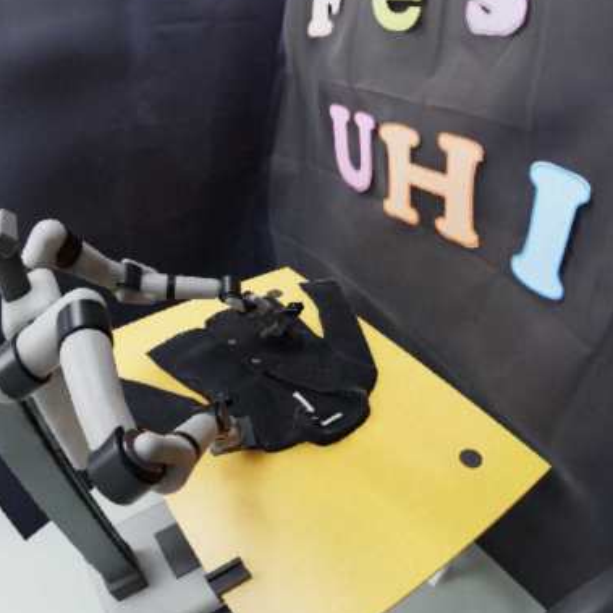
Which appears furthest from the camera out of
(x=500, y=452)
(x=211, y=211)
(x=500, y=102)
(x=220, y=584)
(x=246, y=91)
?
(x=211, y=211)

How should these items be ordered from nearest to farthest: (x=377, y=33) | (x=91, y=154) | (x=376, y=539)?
(x=376, y=539), (x=377, y=33), (x=91, y=154)

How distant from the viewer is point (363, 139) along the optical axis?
4.498 ft

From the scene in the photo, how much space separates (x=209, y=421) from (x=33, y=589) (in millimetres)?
1406

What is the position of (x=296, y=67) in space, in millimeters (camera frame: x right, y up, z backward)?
(-50, 990, -1661)

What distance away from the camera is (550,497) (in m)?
1.095

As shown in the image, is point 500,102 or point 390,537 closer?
point 390,537

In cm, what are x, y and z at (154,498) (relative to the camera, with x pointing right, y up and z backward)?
(-65.6, -78.6, -167.4)

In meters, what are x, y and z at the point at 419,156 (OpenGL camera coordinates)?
(0.299, 0.419, -1.147)

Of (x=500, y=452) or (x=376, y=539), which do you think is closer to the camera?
(x=376, y=539)

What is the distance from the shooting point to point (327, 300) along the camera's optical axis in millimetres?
1505

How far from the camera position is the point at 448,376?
53.68 inches

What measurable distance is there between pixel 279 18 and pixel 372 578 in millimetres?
1886

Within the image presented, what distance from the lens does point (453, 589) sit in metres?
1.303

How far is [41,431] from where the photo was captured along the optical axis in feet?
2.604

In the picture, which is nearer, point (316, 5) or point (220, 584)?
point (220, 584)

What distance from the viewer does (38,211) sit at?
4.257 ft

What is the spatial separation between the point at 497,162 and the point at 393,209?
420 millimetres

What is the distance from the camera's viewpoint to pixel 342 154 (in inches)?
61.70

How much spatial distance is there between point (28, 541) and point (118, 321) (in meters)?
1.040

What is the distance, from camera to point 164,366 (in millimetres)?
1247

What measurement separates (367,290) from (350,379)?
1.746 ft

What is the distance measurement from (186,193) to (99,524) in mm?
1241
